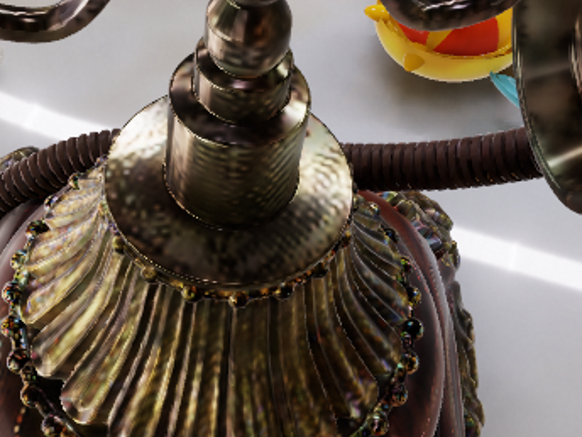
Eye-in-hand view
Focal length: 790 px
Less than 80 cm from the camera: is that where the spot at pixel (462, 244) is? Return a boolean.
Answer: true
The spot at pixel (142, 149) or the spot at pixel (543, 236), which one's closer? Tell me briefly.
Answer: The spot at pixel (142, 149), I think.
What depth does the camera see the spot at pixel (280, 268) at? In centimeters, please. Tell me briefly.
Answer: 15 cm from the camera.
